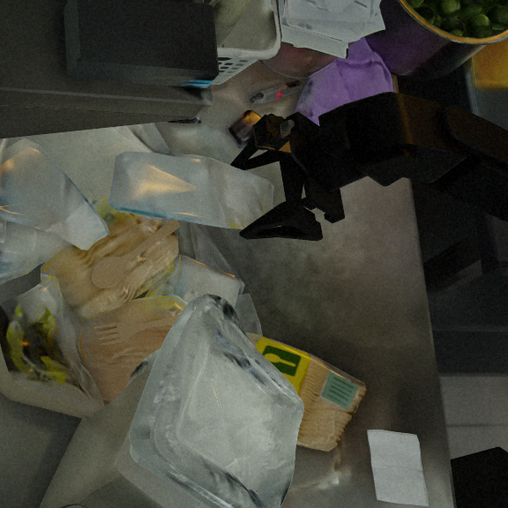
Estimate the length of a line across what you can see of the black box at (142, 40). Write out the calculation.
Actual span ≈ 12.2 cm
Edge pixels: (65, 35), (216, 46)
Apparent span = sqrt((216 - 65)^2 + (46 - 35)^2) = 151 px
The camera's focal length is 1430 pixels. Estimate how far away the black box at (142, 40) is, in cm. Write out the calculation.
Distance = focal length * actual span / apparent span = 1430 * 12.2 / 151 = 115.5 cm
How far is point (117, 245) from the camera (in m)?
1.490
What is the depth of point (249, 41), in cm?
157.8
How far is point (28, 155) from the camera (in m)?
1.438
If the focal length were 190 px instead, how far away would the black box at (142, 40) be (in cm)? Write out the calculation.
Distance = focal length * actual span / apparent span = 190 * 12.2 / 151 = 15.4 cm
